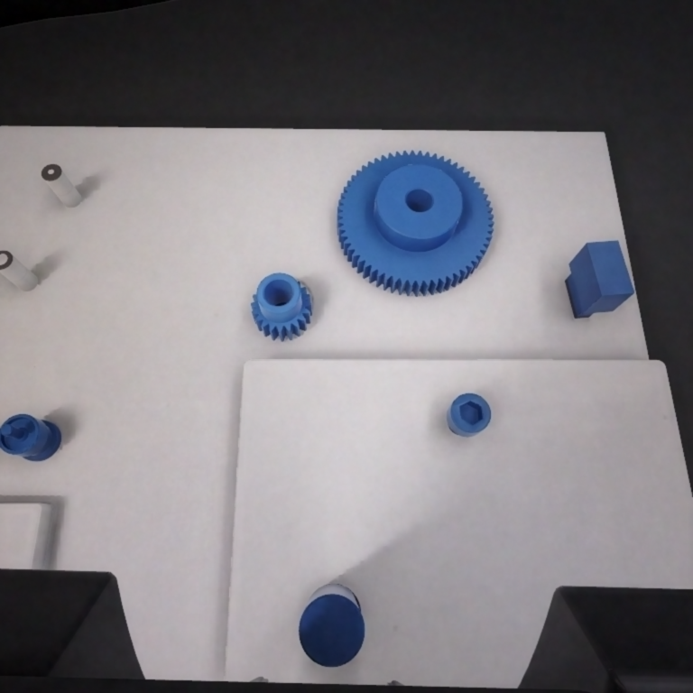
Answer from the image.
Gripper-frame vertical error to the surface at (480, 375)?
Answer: 57 mm up
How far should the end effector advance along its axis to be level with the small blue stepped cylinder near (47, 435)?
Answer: 65 mm
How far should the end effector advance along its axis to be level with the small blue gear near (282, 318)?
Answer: 87 mm
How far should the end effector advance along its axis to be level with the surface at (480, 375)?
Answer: 76 mm
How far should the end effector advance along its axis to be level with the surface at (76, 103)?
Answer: 172 mm
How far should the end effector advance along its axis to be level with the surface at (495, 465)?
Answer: 57 mm
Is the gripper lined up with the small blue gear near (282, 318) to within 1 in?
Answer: No
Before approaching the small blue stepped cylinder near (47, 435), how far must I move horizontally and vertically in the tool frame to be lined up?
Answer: 97 mm left; 40 mm up
